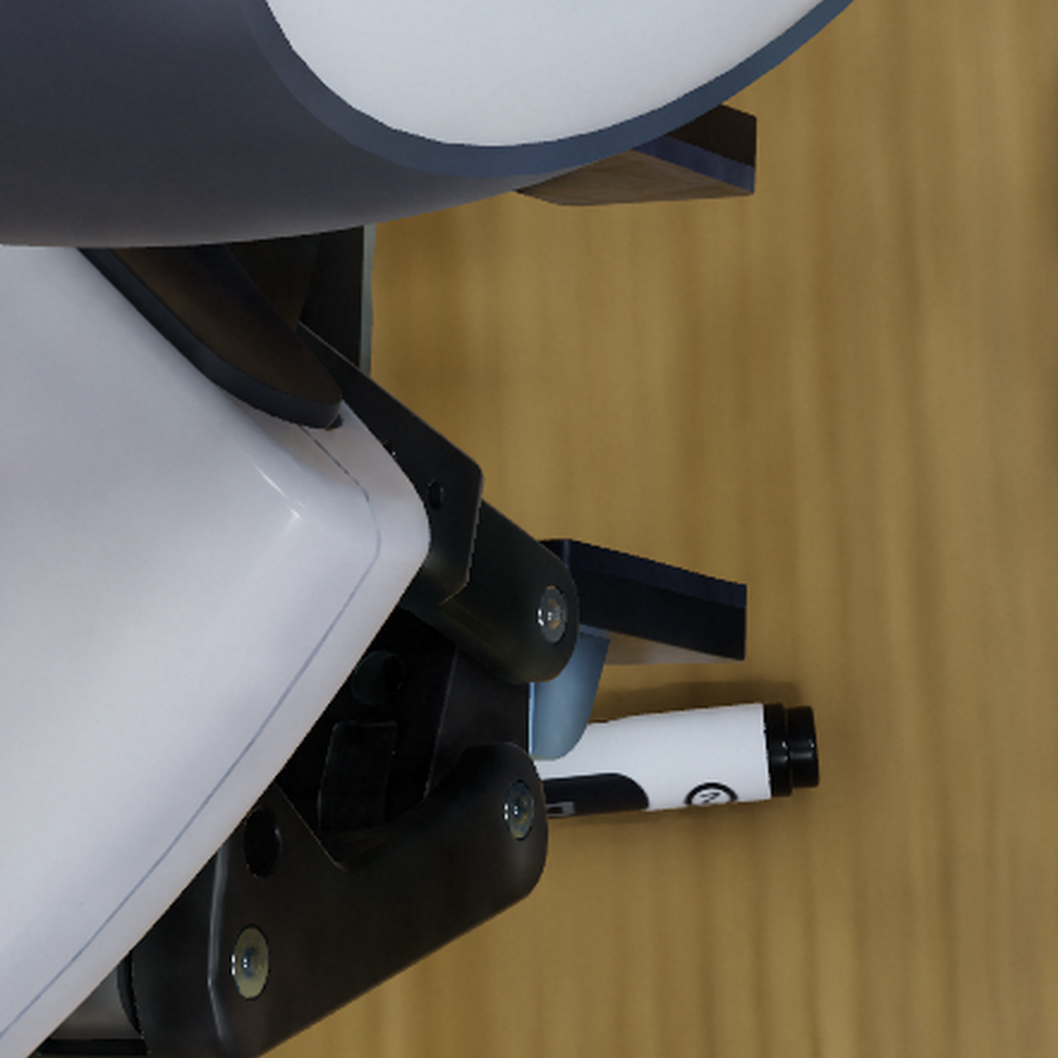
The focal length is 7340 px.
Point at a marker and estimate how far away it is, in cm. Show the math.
Location: (657, 759)
Edge pixels: (671, 711), (681, 806)
Size in the image = sqrt((681 - 671)^2 + (806 - 711)^2) = 96 px
Real size ≈ 1.0 cm
Distance = focal length * real size / size in the image = 7340 * 1.0 / 96 = 76.5 cm
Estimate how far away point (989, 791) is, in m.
0.798
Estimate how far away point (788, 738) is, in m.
0.788
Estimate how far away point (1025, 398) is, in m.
0.805
